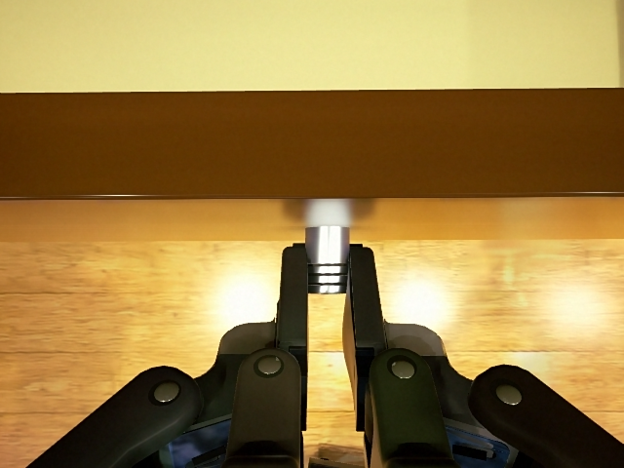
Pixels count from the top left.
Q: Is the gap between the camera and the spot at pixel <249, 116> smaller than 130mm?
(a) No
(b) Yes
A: (b) Yes
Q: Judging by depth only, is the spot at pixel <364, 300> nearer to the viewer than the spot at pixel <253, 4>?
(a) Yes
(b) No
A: (a) Yes
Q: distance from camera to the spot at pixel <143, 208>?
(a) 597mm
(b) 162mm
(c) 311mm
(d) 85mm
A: (d) 85mm
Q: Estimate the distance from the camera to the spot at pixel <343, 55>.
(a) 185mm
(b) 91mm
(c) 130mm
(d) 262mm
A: (a) 185mm
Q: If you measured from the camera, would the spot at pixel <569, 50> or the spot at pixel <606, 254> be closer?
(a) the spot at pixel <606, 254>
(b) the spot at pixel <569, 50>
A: (b) the spot at pixel <569, 50>
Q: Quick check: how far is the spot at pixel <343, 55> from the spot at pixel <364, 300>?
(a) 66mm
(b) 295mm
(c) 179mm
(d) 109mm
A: (d) 109mm
